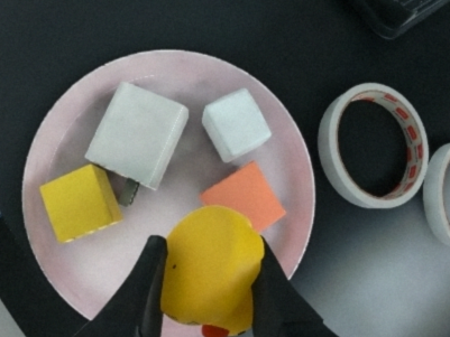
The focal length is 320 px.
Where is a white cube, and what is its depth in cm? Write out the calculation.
Pixel: (231, 133)
Edge pixels: (221, 97), (248, 150)
Size in the image = √((248 - 221)² + (150 - 97)²) = 59 px
Real size ≈ 3.4 cm
Distance = focal length · real size / size in the image = 320 · 3.4 / 59 = 18.4 cm
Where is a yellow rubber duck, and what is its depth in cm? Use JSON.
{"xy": [204, 267], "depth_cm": 10.4}
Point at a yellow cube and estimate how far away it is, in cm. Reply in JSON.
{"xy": [79, 204], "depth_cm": 16.6}
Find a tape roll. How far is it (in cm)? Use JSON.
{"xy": [348, 192], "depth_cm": 19.9}
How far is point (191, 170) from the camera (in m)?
0.21
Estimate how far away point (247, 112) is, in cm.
17.6
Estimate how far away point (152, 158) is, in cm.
17.7
